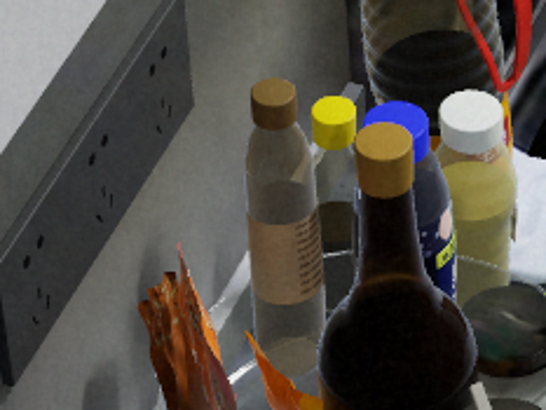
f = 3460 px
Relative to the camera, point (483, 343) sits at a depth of 2.11m.
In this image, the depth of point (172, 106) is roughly 2.06m.
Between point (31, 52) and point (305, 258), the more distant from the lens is point (305, 258).
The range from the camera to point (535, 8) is 2.46m.
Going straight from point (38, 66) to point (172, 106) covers 1.08m.
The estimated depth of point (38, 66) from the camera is 0.98m.
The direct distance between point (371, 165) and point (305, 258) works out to 0.18m.
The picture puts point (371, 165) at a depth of 1.97m.
